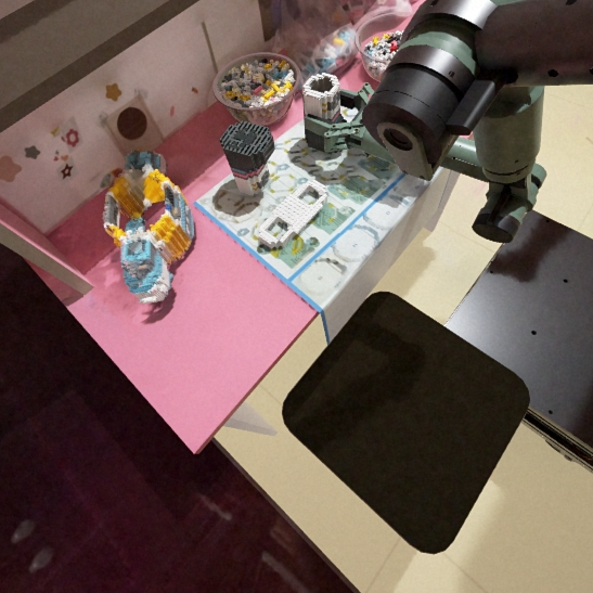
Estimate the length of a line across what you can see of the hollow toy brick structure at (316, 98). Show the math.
Actual span ≈ 6.2 cm
Endpoints: (302, 99), (340, 97)
Span in pixels = √((340 - 302)² + (99 - 97)²) = 38 px
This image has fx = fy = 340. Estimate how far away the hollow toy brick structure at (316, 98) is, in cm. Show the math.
Depth = focal length × actual span / span in pixels = 340 × 6.2 / 38 = 55.5 cm
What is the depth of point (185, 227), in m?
0.555
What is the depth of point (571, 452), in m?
0.842
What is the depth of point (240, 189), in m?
0.605
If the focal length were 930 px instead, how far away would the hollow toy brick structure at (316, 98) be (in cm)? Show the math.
Depth = focal length × actual span / span in pixels = 930 × 6.2 / 38 = 151.7 cm
